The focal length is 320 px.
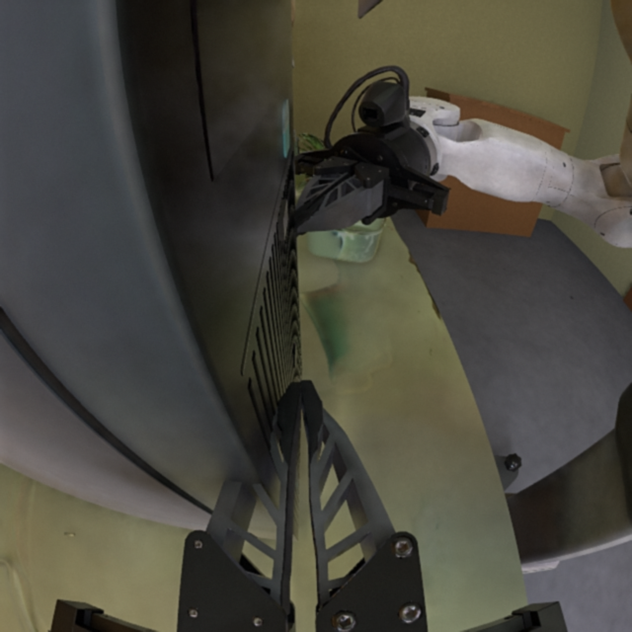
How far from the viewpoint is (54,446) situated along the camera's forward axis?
78mm

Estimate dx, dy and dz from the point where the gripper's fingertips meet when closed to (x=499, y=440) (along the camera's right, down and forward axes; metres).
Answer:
(0.707, 0.447, 0.892)

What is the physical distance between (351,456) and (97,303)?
3.08 inches

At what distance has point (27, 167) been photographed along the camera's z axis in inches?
0.76

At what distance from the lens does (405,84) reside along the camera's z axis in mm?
233

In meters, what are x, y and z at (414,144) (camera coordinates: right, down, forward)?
(0.089, -0.155, 0.250)

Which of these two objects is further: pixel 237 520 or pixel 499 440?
pixel 499 440

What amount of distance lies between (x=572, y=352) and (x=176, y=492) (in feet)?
6.168

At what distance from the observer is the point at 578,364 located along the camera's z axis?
124.9 centimetres

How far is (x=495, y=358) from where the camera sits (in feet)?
4.254

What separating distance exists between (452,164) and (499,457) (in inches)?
40.01

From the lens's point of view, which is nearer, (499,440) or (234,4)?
(234,4)

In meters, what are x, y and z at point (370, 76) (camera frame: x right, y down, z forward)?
(0.052, -0.226, 0.237)

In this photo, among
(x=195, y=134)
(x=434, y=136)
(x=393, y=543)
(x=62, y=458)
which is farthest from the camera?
(x=434, y=136)

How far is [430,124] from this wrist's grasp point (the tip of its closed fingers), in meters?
0.298

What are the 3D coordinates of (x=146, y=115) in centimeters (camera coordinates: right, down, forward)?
(-1.4, -1.7, 2.0)

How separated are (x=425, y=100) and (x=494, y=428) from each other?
3.843 feet

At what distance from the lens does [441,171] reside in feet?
1.033

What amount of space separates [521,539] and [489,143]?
450mm

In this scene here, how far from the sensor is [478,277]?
1731 millimetres

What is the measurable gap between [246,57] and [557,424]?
1.529 metres

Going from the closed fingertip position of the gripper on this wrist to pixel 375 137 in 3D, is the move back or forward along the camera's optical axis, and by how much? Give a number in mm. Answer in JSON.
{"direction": "forward", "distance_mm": 103}

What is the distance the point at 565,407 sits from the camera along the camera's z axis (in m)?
1.085

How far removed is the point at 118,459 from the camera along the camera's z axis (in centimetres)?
7.2

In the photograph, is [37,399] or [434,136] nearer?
[37,399]

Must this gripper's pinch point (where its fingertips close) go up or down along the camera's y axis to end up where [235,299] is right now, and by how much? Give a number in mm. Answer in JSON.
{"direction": "up", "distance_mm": 34}

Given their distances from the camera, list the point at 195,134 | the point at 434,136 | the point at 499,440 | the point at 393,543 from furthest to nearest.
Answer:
the point at 499,440 > the point at 434,136 > the point at 393,543 > the point at 195,134
